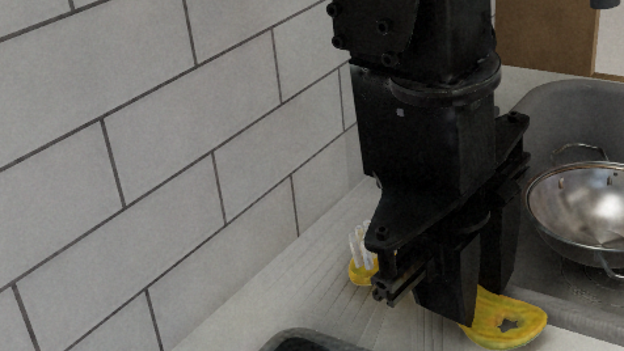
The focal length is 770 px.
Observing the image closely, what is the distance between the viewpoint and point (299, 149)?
374 mm

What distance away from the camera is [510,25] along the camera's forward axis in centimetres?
54.6

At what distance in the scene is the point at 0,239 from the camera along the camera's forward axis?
0.805 ft

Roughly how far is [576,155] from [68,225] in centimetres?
37.0

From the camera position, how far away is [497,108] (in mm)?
485

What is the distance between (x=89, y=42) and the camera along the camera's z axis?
0.26 meters

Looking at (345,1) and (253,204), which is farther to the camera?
(253,204)

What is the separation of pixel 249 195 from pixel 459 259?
0.11m

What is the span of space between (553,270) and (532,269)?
0.01m

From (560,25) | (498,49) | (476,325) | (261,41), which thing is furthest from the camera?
(498,49)

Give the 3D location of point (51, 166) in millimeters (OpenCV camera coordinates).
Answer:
(-85, -3, 256)

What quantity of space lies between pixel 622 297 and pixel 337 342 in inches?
7.19

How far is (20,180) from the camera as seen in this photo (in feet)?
0.81

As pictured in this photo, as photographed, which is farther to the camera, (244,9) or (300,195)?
(300,195)

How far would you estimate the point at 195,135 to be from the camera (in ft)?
1.02

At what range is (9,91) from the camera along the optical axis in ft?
0.78

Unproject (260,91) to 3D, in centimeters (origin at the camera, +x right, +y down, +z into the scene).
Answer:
(-2.2, -3.7, 33.9)

